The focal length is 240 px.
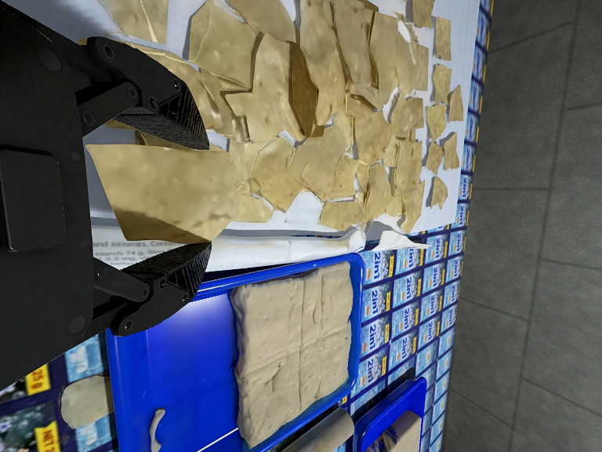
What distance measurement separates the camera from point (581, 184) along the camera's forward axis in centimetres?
75.2

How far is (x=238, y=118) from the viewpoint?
262 millimetres

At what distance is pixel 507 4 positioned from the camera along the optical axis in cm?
82.4

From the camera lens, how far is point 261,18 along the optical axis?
264mm

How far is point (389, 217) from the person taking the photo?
1.523 ft

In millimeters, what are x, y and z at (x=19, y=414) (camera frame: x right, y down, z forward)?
(-234, 157, 198)

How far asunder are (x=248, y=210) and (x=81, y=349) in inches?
7.94

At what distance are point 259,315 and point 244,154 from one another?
0.194m

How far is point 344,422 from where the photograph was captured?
0.411m

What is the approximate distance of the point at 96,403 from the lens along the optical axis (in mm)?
225

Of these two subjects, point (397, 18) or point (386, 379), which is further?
point (386, 379)

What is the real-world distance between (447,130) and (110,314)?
0.670m

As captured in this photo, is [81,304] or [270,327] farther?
[270,327]

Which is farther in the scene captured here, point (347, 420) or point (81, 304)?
point (347, 420)

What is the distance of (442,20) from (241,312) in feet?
2.090

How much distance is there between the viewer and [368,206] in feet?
1.339

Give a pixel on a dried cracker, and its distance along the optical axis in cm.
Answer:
[165,183], 17.0 cm

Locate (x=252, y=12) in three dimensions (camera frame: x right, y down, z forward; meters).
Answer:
(-0.053, -0.230, 0.257)

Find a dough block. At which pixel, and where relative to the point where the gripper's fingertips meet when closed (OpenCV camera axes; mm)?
(291,371), offset (62, 230, 142)
